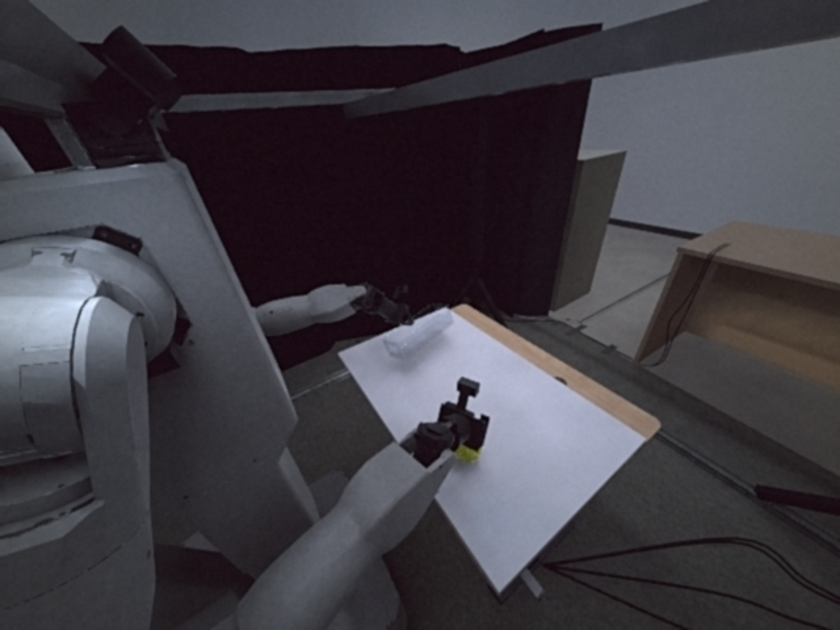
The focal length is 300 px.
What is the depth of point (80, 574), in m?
0.22
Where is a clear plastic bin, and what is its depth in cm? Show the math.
Location: (423, 330)
Edges: (388, 354), (450, 310)
Size in pixels = √((450 − 388)² + (354 − 310)²) = 76 px
True size ≈ 26.3 cm
Distance from the camera = focal length × true size / size in pixels = 300 × 26.3 / 76 = 103.8 cm
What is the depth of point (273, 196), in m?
1.58
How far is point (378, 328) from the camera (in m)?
2.29
